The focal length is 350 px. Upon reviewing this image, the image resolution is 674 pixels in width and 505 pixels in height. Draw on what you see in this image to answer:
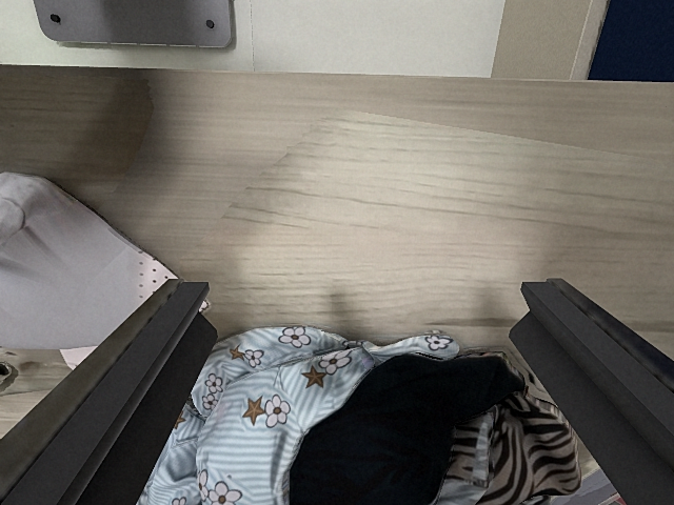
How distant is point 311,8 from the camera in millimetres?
828

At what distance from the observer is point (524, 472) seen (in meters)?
0.260

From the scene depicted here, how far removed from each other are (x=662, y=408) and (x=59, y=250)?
0.296 metres

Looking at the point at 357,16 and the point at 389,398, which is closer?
the point at 389,398

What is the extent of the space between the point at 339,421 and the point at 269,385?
0.055m

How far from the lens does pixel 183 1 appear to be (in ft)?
2.602

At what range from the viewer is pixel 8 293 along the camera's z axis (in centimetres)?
23.2

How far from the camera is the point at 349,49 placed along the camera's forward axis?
862 millimetres

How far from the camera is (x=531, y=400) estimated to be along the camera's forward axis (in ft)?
0.890

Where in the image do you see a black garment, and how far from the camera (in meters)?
(362, 465), 0.230 meters

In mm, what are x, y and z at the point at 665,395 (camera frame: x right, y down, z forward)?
(60, 26, 64)

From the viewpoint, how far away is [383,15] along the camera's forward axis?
2.733 feet

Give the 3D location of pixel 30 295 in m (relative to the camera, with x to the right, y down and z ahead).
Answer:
(-0.207, 0.029, 0.234)

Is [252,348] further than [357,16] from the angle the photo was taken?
No

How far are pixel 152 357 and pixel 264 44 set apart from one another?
3.147 ft

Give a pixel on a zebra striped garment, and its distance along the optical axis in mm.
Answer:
(474,443), 248 mm

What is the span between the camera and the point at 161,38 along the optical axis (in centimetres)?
82.2

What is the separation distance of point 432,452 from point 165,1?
1.010 meters

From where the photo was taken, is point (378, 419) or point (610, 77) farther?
point (610, 77)
